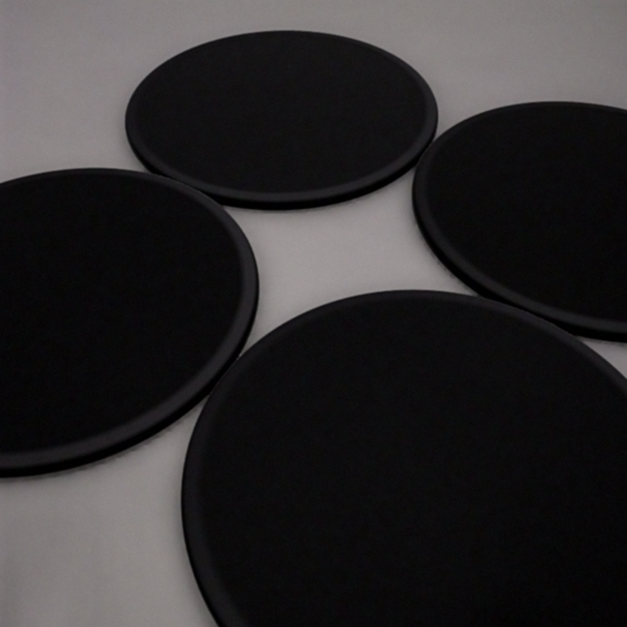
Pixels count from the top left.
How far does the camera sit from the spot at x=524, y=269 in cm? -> 20.4 centimeters.
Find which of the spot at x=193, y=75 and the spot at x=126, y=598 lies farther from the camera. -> The spot at x=193, y=75.
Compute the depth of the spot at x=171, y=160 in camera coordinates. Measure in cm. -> 23.9 centimeters.
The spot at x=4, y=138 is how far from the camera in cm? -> 25.6 centimeters.
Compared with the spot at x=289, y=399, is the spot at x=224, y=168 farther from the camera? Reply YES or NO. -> YES.
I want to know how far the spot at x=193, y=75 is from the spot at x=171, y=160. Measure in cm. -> 5.4 centimeters.
